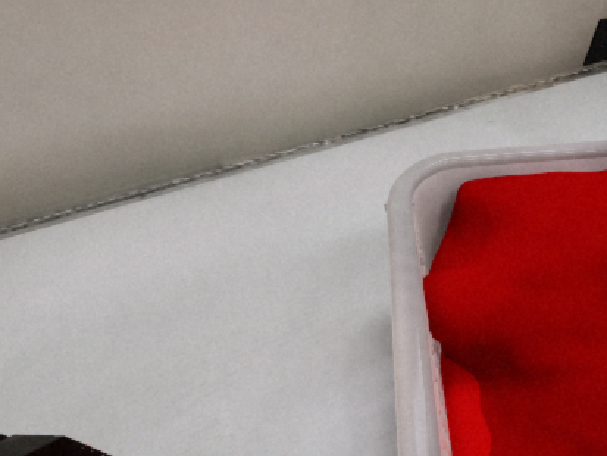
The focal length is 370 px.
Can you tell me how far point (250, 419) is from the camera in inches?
9.01

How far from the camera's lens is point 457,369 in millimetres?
170

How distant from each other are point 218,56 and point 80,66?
10.4 cm

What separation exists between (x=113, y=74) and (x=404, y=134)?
0.273 m

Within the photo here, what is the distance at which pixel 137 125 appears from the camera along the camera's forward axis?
1.311ft

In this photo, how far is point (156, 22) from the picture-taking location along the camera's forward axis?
34.8 centimetres

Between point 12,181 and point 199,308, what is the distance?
229mm

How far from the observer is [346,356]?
0.241 metres

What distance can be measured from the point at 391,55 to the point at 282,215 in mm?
225

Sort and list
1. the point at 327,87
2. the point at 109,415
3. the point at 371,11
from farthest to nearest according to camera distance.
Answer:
the point at 327,87 > the point at 371,11 > the point at 109,415

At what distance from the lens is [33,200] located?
16.82 inches

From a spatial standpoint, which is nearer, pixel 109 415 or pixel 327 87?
pixel 109 415

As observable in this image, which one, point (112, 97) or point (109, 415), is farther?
point (112, 97)

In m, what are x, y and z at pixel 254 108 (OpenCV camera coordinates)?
(-0.039, -0.122, 0.414)

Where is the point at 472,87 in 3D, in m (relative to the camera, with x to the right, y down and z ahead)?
(0.234, -0.190, 0.466)

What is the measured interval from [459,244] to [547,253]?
0.050 meters

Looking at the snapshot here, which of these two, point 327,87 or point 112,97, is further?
point 327,87

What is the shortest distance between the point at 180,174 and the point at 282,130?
0.118 meters

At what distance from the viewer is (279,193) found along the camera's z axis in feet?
1.234

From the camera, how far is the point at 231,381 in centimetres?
24.9

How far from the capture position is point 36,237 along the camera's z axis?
391 mm

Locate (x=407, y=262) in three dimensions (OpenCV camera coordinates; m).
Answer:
(0.046, 0.015, 0.150)

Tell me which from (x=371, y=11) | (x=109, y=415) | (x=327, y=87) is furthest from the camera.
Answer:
(x=327, y=87)
